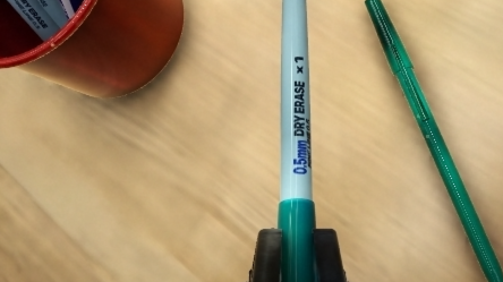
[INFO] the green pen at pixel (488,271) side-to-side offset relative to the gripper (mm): right 77
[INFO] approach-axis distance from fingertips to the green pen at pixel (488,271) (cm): 5
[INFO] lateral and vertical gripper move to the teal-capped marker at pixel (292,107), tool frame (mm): left 1, up 40
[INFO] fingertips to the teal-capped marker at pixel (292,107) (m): 0.05
